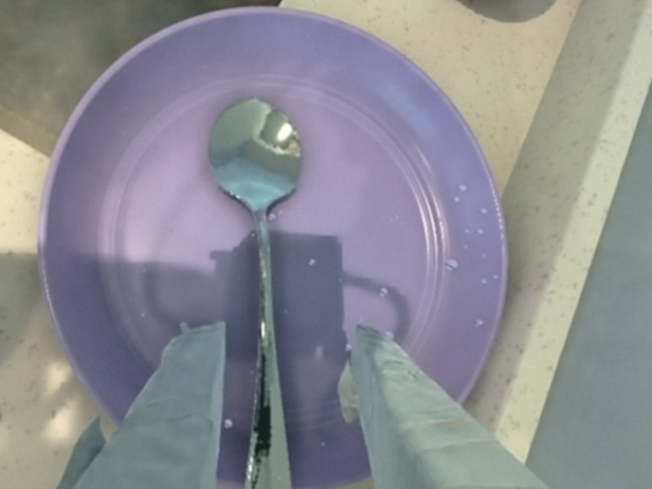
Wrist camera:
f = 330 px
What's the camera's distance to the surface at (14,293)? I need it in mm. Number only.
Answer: 108
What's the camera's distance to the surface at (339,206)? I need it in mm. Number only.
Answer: 175
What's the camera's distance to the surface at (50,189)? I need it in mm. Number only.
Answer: 98
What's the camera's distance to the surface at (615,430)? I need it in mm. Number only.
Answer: 137
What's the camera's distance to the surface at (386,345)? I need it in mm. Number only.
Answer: 93
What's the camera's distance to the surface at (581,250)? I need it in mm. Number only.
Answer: 179
